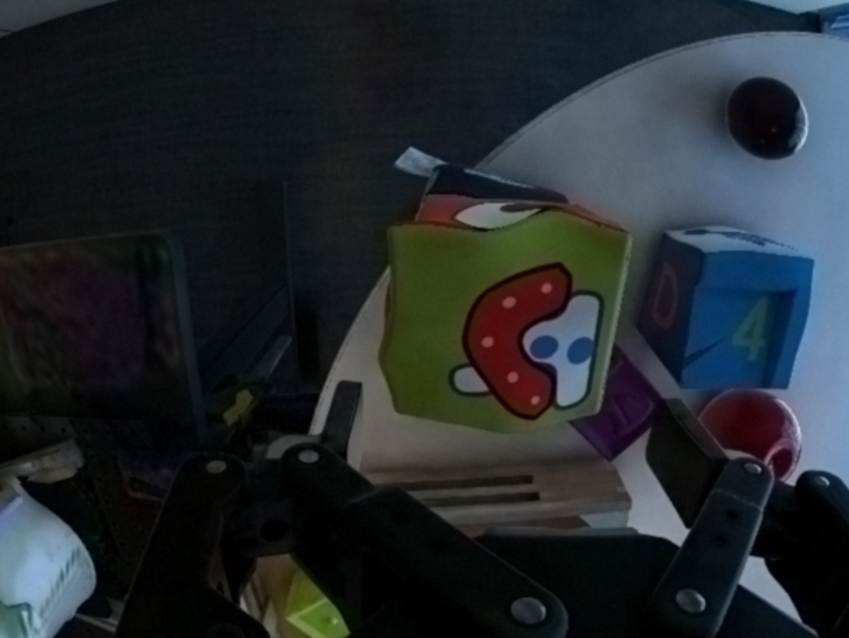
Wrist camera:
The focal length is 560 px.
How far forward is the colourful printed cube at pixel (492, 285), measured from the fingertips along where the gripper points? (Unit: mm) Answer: 32 millimetres
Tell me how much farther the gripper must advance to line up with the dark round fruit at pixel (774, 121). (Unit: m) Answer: 0.144 metres
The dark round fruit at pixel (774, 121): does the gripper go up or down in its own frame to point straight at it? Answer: Up
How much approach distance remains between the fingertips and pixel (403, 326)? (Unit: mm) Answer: 33 millimetres
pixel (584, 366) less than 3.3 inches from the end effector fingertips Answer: Yep
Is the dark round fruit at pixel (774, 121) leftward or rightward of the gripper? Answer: Right
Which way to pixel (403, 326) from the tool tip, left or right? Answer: Left
